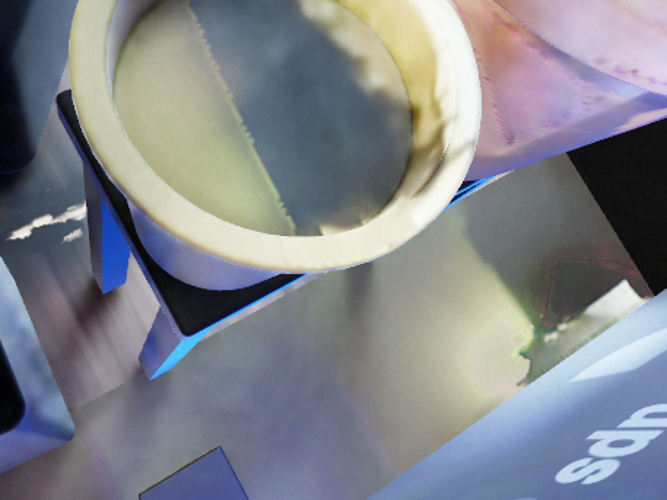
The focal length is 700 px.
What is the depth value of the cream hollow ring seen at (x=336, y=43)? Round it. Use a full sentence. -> The z-distance from the camera to the cream hollow ring seen at (x=336, y=43) is 25 cm.
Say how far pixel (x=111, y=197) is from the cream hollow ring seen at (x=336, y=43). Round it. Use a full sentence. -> Between pixel (x=111, y=197) and the cream hollow ring seen at (x=336, y=43), the distance is 14 cm.
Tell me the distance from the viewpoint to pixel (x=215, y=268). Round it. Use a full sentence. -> The estimated depth of pixel (x=215, y=268) from the camera is 26 cm.
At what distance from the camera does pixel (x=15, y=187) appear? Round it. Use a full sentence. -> From the viewpoint of this photo, pixel (x=15, y=187) is 71 cm away.
